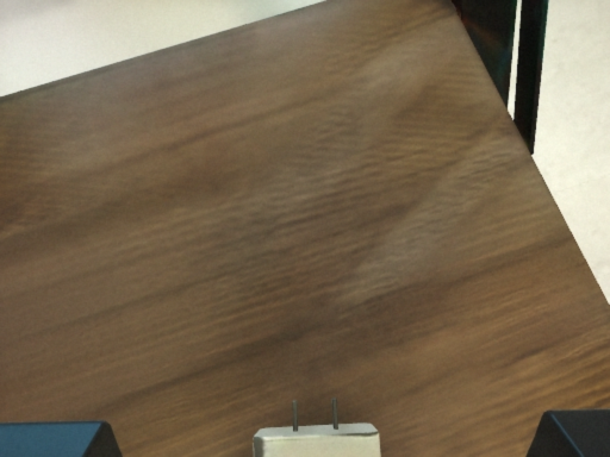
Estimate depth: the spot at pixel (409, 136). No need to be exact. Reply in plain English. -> Relative to the camera, the spot at pixel (409, 136) sits at a depth of 0.21 m.
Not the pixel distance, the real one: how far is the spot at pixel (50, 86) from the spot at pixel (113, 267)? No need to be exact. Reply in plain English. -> The real-world distance between the spot at pixel (50, 86) and the spot at pixel (113, 267) is approximately 0.09 m.
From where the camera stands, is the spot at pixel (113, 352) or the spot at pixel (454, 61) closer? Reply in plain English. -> In this photo, of the spot at pixel (113, 352) and the spot at pixel (454, 61), the one closer to the camera is the spot at pixel (113, 352).
